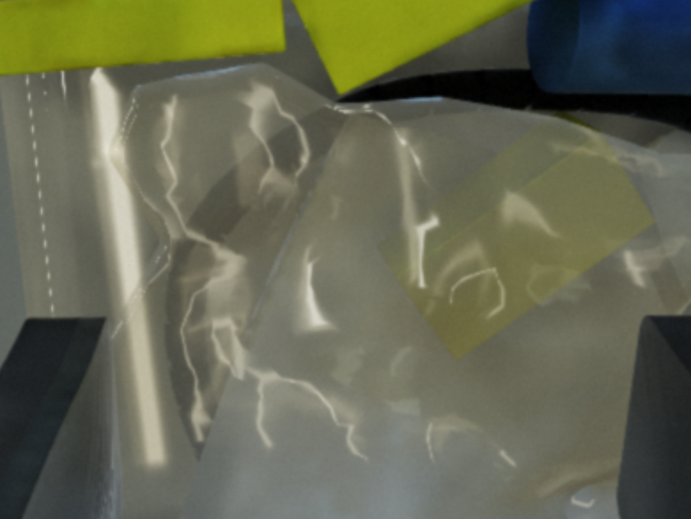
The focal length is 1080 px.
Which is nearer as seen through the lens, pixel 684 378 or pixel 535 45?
pixel 684 378

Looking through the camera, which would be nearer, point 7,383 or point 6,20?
point 7,383

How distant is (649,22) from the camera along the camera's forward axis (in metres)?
0.24

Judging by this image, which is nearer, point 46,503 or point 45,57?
point 46,503

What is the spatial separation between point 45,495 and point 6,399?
0.43 inches

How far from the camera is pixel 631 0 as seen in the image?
23.6 centimetres

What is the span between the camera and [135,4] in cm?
21.3

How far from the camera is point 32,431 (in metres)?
0.08

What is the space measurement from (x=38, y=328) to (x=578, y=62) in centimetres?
17.1

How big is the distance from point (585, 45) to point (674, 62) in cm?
2.2

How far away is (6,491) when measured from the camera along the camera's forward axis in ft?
0.23

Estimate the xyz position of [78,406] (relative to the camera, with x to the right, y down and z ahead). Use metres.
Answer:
(-0.020, 0.011, 0.082)

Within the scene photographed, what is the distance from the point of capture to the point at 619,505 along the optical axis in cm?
10.5

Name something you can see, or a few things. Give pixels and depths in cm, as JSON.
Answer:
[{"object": "flat yellow block", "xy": [162, 38], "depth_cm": 21.5}]

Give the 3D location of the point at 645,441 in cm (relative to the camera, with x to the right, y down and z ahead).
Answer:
(2.7, 1.6, 9.7)

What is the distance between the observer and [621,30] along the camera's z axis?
23.5 centimetres

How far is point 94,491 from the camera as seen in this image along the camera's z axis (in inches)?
3.41
